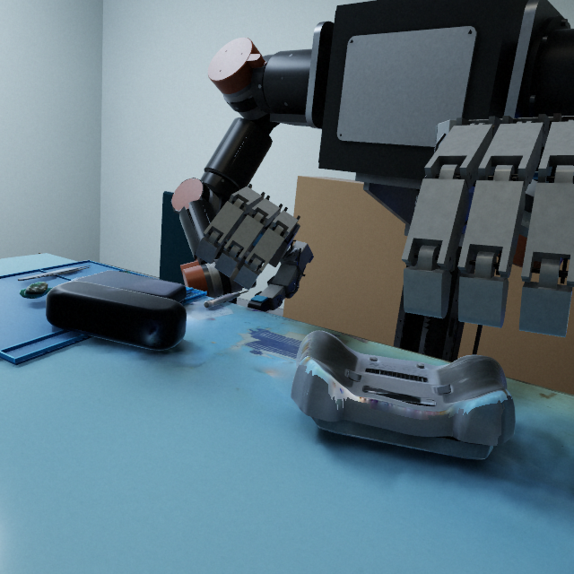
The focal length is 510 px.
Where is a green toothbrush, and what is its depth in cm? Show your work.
Pixel: (37, 292)
Edges: (23, 296), (48, 284)
Size in pixels = √((48 − 23)² + (296 − 284)²) = 28 px
Physical size ≈ 3.2 cm
Distance from the camera = focal length × physical size ÷ size in pixels = 510 × 3.2 ÷ 28 = 58.3 cm
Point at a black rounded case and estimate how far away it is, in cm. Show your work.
Pixel: (130, 318)
Edges: (45, 300), (185, 329)
Size in pixels = √((185 − 45)² + (329 − 300)²) = 143 px
Physical size ≈ 14.4 cm
Distance from the camera = focal length × physical size ÷ size in pixels = 510 × 14.4 ÷ 143 = 51.4 cm
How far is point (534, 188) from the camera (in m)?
0.575
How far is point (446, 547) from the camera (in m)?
0.279
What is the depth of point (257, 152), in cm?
117.9
